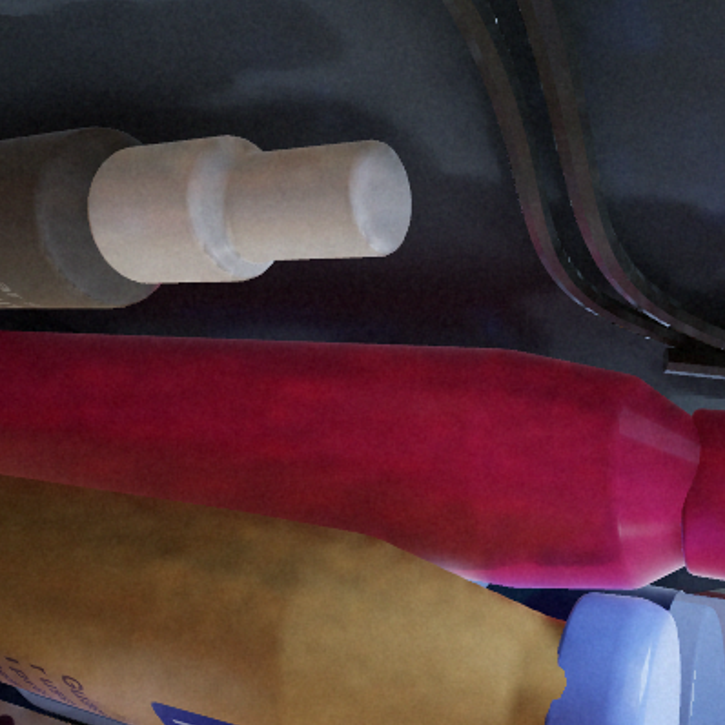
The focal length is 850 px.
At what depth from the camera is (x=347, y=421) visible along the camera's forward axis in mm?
171

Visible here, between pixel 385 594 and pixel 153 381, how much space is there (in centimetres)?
8.2

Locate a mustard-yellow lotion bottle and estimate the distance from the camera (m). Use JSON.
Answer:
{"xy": [40, 600], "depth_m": 0.165}

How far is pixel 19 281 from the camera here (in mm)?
147

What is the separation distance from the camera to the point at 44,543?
169 millimetres

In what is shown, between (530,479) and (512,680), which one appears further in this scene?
(530,479)

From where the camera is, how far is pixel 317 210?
11.9 cm

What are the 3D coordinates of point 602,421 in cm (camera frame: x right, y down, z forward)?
(4.2, 1.0, 15.2)

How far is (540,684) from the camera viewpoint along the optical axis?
5.17 inches

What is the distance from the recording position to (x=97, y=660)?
0.160 metres

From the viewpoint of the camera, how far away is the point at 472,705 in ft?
0.438

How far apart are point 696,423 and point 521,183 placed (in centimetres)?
5.7

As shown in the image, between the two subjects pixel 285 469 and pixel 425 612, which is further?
pixel 285 469

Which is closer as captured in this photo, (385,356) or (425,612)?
(425,612)

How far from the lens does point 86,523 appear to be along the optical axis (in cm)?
16.9

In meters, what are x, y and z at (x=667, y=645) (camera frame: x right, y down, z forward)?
(0.048, 0.044, 0.140)

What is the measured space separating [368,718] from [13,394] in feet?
0.420

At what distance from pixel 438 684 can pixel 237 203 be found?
3.10 inches
